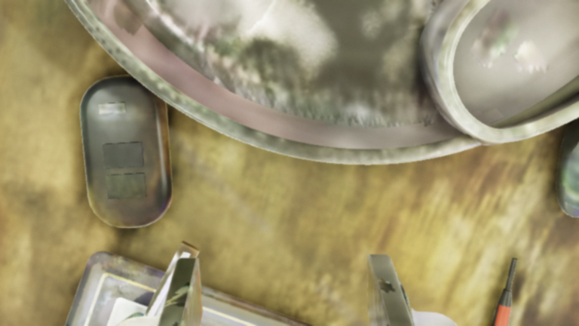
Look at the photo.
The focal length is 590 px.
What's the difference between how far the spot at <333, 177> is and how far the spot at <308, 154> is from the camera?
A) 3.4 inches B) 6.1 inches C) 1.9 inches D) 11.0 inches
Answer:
C)
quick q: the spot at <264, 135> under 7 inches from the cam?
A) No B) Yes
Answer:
A)
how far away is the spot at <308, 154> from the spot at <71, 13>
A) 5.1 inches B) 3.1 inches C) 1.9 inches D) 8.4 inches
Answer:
A)
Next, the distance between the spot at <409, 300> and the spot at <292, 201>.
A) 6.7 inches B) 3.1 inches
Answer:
B)
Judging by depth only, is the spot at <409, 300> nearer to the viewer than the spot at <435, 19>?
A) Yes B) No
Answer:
B)
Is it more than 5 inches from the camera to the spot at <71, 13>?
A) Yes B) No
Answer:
A)
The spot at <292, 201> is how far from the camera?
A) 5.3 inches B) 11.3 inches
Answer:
B)
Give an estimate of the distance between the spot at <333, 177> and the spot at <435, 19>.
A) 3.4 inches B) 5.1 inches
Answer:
A)
